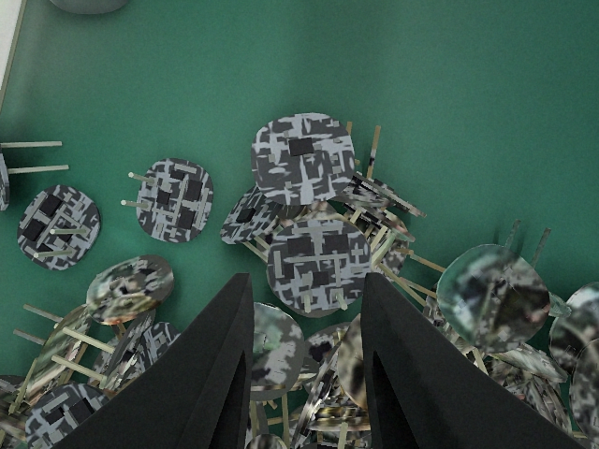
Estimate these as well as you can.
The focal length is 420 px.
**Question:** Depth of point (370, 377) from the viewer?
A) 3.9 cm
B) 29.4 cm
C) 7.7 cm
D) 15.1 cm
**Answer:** C

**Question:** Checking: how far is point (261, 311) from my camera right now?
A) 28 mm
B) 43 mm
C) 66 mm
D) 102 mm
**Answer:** D

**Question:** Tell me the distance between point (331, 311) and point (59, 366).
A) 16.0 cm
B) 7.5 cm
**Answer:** B

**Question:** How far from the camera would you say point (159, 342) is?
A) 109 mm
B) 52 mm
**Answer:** A

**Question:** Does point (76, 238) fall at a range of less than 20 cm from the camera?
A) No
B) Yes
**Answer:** B

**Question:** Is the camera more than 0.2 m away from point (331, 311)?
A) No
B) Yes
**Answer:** A

